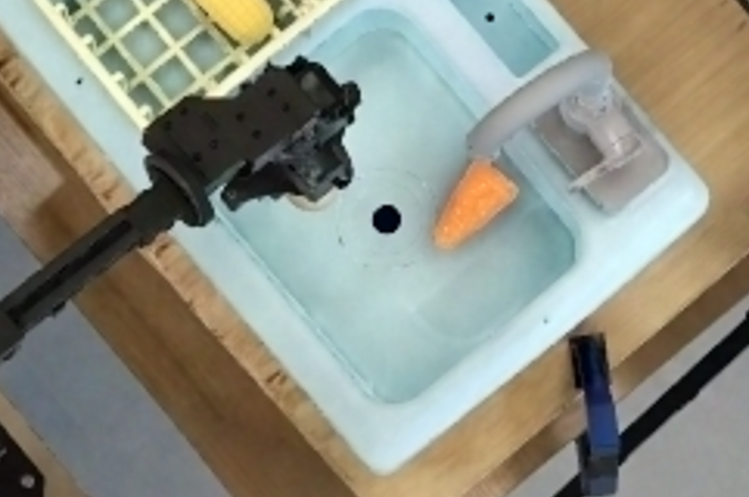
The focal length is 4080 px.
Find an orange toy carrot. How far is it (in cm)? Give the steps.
Position in the image: (486, 197)
Edges: (435, 239), (499, 174)
Span in pixels = √((499 − 435)² + (239 − 174)²) = 91 px
True span ≈ 5.7 cm
Distance = focal length × true span ÷ span in pixels = 4080 × 5.7 ÷ 91 = 255.6 cm
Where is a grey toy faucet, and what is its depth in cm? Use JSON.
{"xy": [588, 91], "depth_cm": 233.3}
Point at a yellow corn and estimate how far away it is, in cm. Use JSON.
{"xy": [228, 4], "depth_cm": 246.5}
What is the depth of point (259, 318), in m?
2.430
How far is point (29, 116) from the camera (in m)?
2.540
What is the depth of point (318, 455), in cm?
251.7
